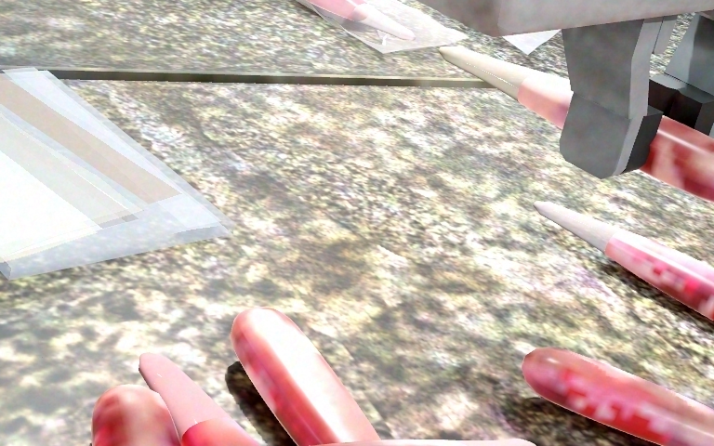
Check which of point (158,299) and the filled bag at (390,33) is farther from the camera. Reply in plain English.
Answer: The filled bag at (390,33) is the more distant one.
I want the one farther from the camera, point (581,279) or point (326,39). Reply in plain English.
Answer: Probably point (326,39).
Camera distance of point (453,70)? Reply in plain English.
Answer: 558 mm.
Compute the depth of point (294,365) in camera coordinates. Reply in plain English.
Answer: It's roughly 292 mm from the lens.
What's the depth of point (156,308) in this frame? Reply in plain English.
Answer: Its depth is about 328 mm.
